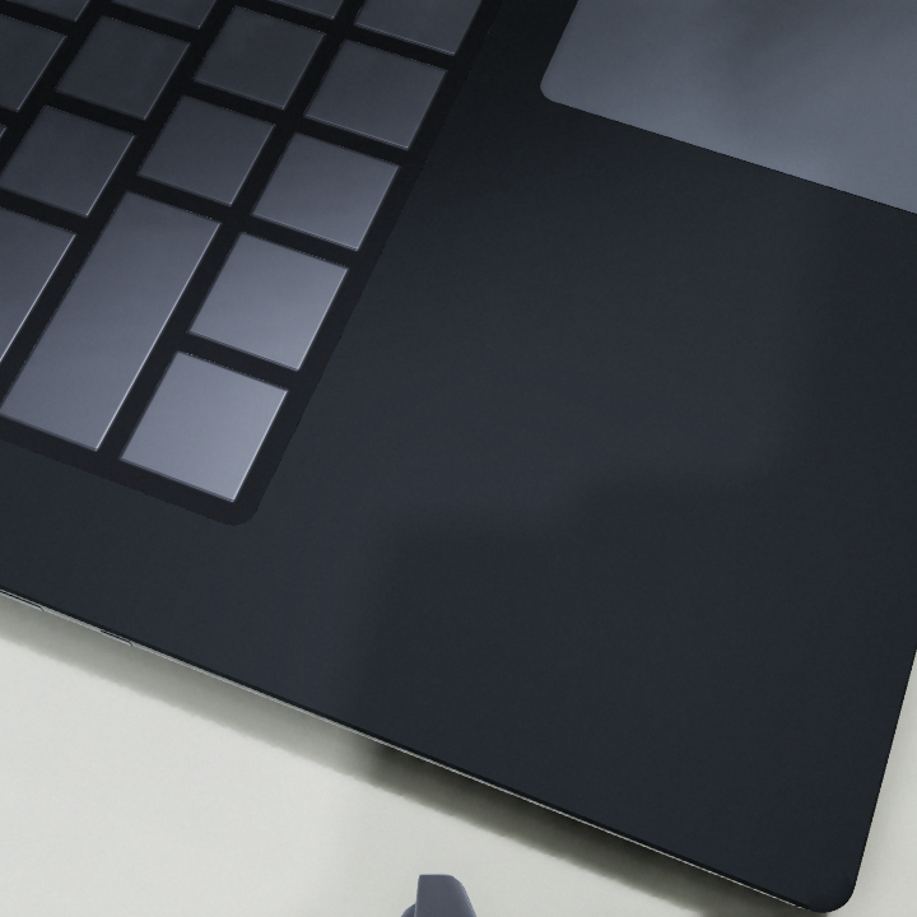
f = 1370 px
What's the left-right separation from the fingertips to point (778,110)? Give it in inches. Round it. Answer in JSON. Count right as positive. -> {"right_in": 2}
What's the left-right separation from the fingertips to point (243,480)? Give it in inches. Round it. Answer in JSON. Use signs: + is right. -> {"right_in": -1}
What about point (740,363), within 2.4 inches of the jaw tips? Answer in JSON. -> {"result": false}
